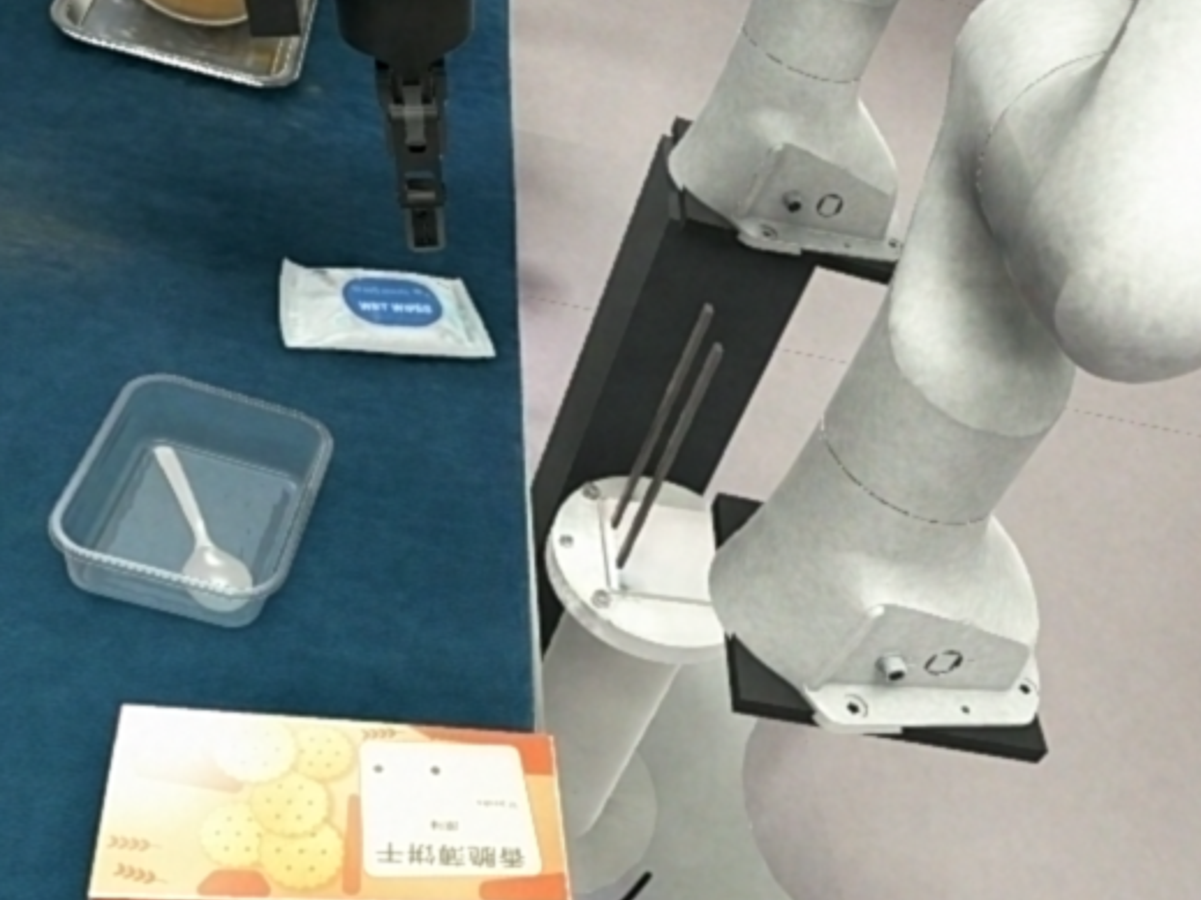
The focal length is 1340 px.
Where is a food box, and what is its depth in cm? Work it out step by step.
Pixel: (454, 878)
Opposite edges: (99, 828), (564, 845)
Size in the image = √((564 − 99)² + (845 − 828)²) = 465 px
Real size ≈ 19.7 cm
Depth = focal length × real size ÷ size in the image = 1340 × 19.7 ÷ 465 = 56.8 cm
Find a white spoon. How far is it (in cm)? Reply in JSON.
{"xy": [234, 574], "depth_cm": 71.6}
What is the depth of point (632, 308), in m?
1.208
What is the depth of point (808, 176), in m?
1.128
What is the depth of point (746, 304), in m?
1.207
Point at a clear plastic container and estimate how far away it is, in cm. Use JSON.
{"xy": [274, 459], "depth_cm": 78.0}
